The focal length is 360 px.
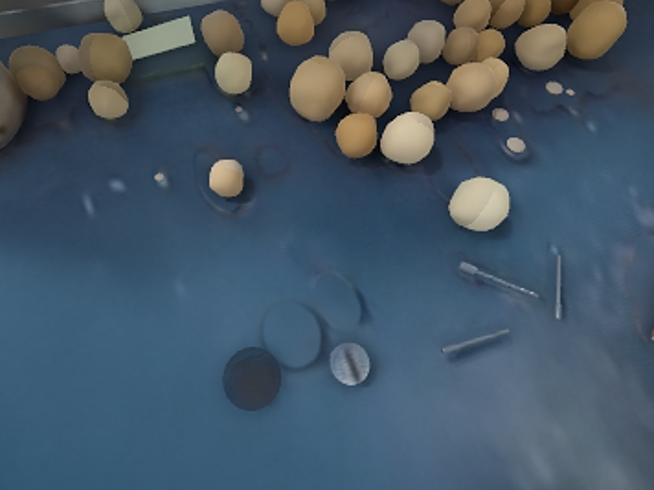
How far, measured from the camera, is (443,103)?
24.0 centimetres

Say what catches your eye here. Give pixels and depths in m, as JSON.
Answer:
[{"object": "short silver cylinder", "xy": [351, 358], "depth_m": 0.191}]

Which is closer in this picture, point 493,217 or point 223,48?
point 493,217

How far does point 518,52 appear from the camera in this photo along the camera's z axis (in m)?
0.28

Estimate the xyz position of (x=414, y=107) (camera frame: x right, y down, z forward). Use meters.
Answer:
(0.057, -0.096, 0.249)

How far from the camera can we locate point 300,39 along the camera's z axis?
0.26m

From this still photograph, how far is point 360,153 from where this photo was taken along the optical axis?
228mm

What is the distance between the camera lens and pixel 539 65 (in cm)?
27.5

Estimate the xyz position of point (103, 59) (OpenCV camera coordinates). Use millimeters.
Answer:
(-152, -125, 216)

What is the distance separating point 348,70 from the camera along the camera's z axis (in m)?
0.25

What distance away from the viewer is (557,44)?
0.26 meters

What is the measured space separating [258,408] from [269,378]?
14 mm

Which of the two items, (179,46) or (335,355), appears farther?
(179,46)

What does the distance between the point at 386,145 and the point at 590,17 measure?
182 mm

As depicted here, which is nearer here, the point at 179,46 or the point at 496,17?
the point at 179,46

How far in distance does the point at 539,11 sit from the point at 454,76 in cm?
11.6

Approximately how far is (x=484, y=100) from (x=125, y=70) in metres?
0.25

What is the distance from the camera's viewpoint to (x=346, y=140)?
22.4cm
